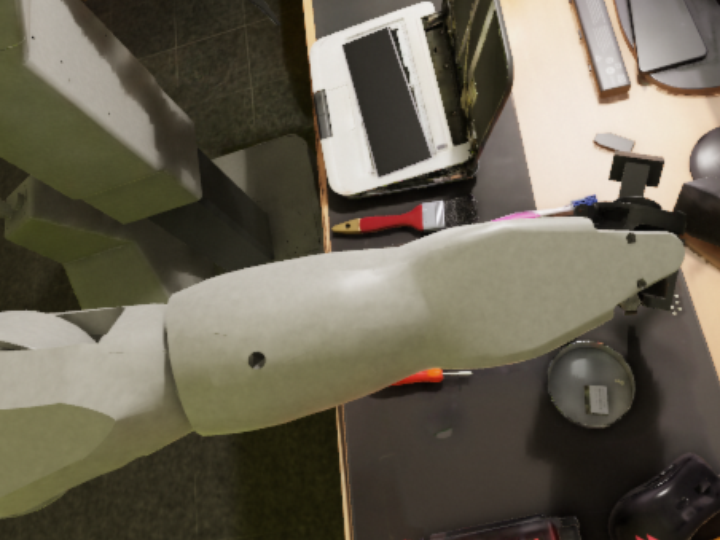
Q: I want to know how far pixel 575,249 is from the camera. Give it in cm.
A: 37.4
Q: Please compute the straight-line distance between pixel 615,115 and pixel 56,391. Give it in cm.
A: 69.5
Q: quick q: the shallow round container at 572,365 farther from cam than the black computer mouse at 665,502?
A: Yes.
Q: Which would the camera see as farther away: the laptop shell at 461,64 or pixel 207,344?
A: laptop shell at 461,64
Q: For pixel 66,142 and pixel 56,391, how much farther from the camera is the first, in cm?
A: 44.4
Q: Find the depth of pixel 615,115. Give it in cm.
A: 74.4
